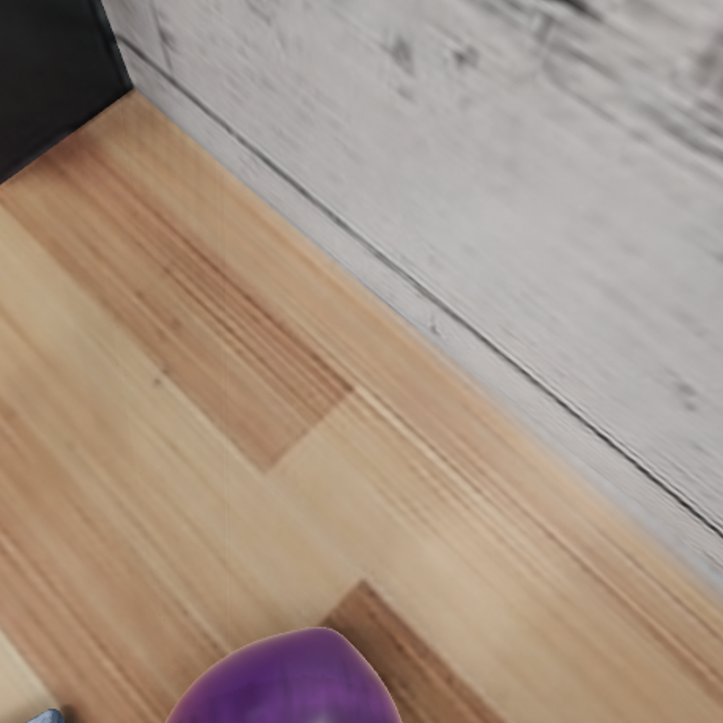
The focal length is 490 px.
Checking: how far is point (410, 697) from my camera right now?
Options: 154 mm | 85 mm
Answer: 85 mm
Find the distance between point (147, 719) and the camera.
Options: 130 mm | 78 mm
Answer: 78 mm
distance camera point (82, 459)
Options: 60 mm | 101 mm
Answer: 101 mm
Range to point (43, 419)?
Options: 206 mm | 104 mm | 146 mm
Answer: 104 mm
